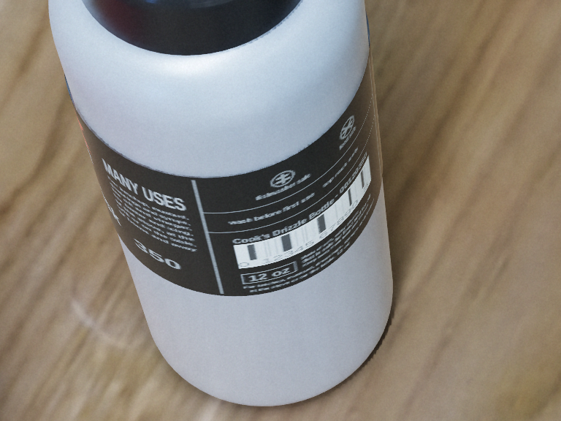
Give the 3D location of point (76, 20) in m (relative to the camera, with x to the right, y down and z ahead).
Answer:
(-0.038, -0.035, 0.399)

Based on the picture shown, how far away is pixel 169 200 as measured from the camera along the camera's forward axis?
42.5 cm

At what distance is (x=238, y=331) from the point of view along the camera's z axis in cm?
47.4

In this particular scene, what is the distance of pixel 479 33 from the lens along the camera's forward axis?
1.840 feet

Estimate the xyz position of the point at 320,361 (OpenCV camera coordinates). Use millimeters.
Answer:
(9, 35, 495)

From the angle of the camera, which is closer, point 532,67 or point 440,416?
point 440,416

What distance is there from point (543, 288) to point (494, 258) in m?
0.014

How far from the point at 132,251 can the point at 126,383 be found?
0.067 meters

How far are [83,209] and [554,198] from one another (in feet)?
0.390

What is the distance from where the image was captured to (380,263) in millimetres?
489

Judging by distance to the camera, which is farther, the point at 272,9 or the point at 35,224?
the point at 35,224

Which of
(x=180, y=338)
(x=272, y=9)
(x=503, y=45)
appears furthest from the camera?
(x=503, y=45)

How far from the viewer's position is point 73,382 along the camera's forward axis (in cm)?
52.2

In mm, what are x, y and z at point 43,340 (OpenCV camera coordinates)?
(-58, 32, 529)

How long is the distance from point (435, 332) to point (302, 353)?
46 millimetres

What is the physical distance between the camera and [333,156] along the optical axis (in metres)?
0.426

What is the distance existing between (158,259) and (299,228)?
34mm

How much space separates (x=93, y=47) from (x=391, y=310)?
0.497 feet

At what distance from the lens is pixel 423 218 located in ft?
1.757

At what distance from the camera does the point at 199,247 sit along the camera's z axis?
440 millimetres

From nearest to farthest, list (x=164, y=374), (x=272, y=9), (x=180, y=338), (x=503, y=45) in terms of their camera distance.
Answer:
(x=272, y=9), (x=180, y=338), (x=164, y=374), (x=503, y=45)

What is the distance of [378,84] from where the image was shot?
556 millimetres

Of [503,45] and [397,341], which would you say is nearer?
[397,341]
